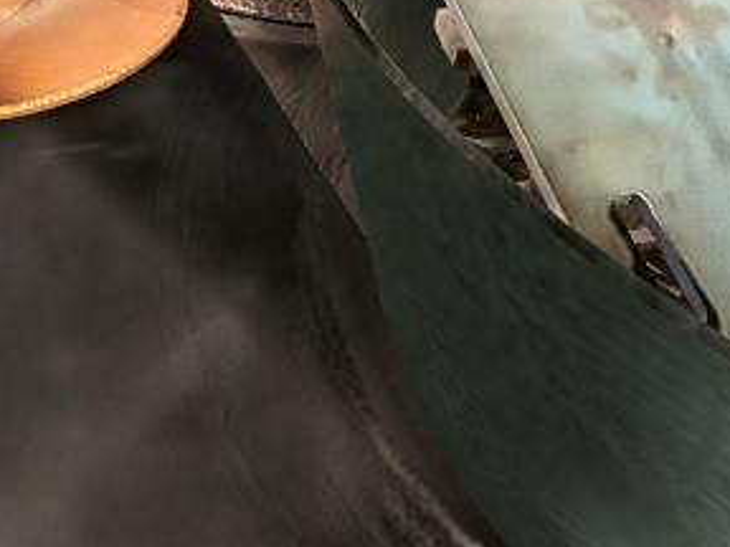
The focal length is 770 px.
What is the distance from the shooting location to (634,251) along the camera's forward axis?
13.4 centimetres

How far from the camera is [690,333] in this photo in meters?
0.056

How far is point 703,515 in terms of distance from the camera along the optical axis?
0.069m

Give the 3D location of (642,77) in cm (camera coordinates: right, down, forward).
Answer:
(5.6, -3.9, 15.3)

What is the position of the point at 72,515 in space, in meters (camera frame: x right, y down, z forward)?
(-0.051, 0.043, 0.135)

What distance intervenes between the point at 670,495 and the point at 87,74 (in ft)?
0.667

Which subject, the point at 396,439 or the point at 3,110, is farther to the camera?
the point at 3,110

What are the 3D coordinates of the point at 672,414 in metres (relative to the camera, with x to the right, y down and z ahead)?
(0.027, 0.012, 0.064)

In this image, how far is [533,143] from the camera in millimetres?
144

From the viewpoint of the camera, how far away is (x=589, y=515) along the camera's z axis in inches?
3.50

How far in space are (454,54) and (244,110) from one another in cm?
6.5

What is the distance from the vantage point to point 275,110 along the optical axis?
0.217 m

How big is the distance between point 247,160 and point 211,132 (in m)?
0.016

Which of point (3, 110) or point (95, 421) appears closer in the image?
point (95, 421)

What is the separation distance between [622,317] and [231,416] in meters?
0.100

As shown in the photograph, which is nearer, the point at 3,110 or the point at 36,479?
the point at 36,479

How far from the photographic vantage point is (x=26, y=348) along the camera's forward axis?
163 millimetres

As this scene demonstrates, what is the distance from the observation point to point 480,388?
98mm

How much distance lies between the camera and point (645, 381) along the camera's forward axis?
2.53 inches

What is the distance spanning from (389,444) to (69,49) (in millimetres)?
160

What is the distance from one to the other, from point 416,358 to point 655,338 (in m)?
0.066
